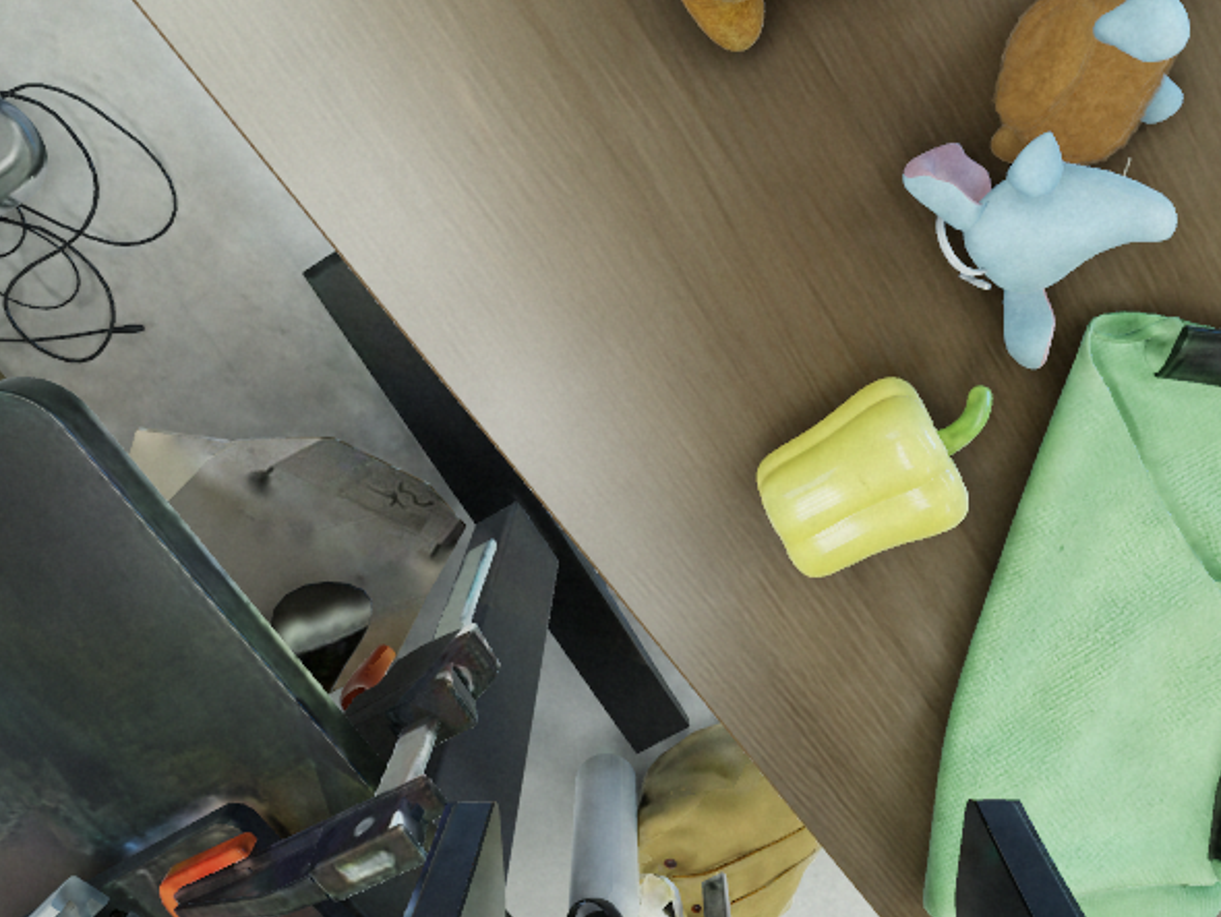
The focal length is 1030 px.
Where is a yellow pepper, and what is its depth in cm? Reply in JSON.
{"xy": [884, 464], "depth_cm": 28.9}
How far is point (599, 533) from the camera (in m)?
0.340
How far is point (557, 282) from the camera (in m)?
0.307
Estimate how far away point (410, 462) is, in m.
1.048
